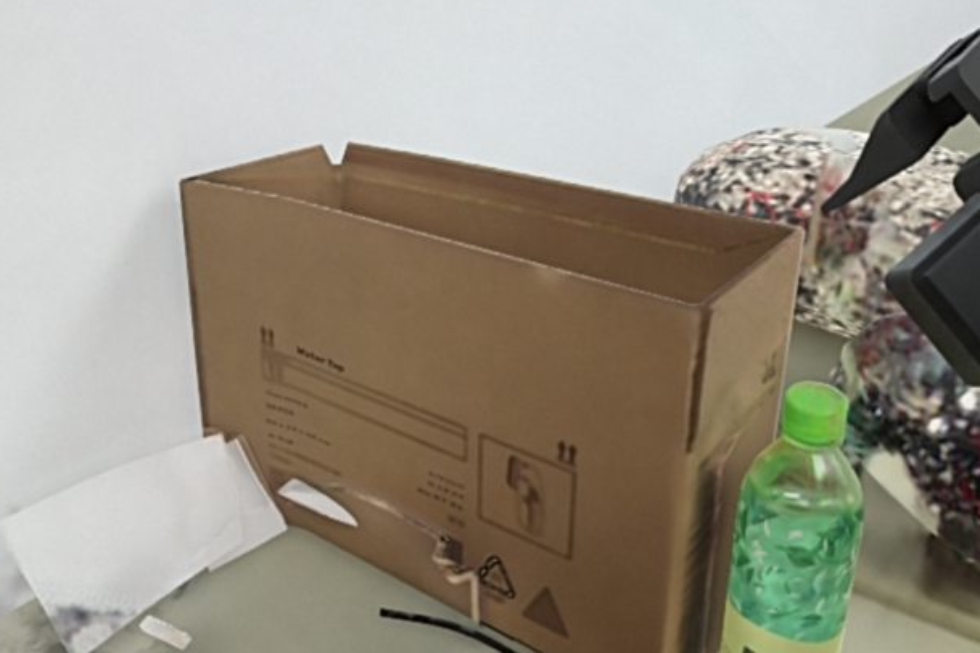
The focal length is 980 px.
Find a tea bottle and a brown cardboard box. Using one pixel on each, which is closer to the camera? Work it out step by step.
Tea bottle: at (810, 501), depth ≈ 46.9 cm
Brown cardboard box: at (435, 346), depth ≈ 55.2 cm
Compare the depths: 46.9 < 55.2
Closer to the camera: tea bottle
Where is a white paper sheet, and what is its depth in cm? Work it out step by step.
Position in the image: (110, 538)
Opposite edges: (106, 471), (177, 586)
Apparent size = √((177 − 106)² + (586 − 471)²) = 135 px
True size ≈ 8.5 cm
Depth = focal length × true size / apparent size = 980 × 8.5 / 135 = 61.7 cm
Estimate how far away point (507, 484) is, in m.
0.555
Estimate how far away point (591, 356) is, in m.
0.492
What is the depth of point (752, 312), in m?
0.513
